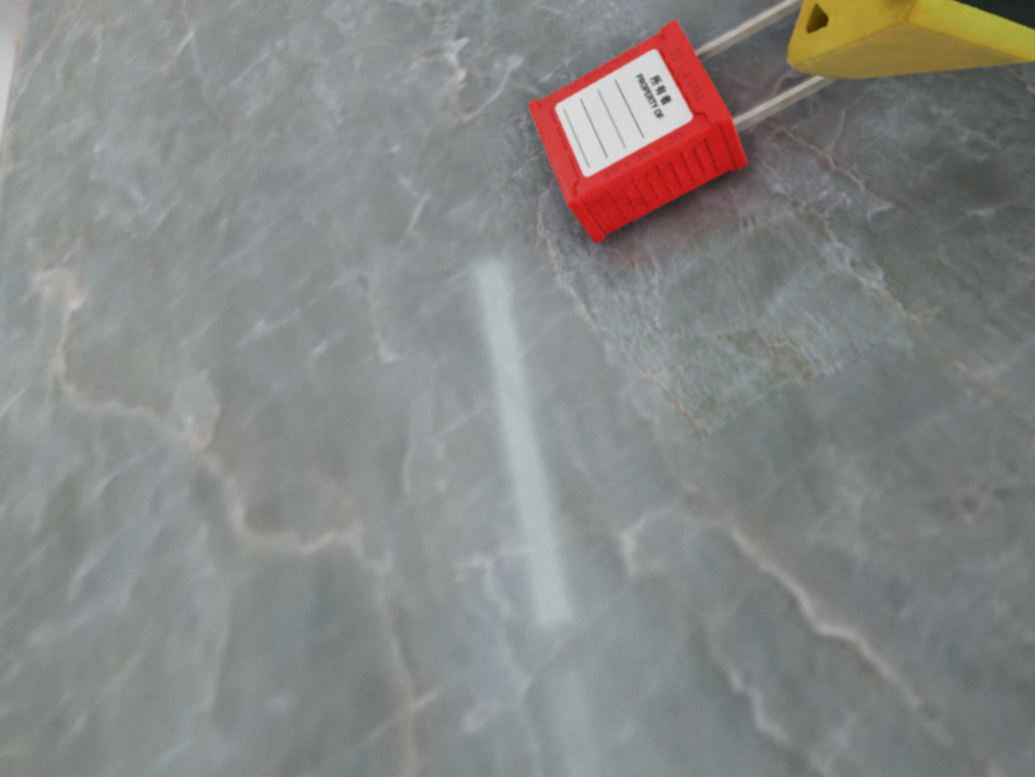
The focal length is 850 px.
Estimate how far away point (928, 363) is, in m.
0.18
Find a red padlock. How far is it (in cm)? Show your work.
Pixel: (616, 177)
Endpoints: (655, 35), (726, 171)
Size in pixels = √((726 − 655)² + (171 − 35)²) = 153 px
Real size ≈ 4.0 cm
Distance = focal length × real size ÷ size in pixels = 850 × 4.0 ÷ 153 = 22.2 cm
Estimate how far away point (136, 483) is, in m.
0.26
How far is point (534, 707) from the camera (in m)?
0.19
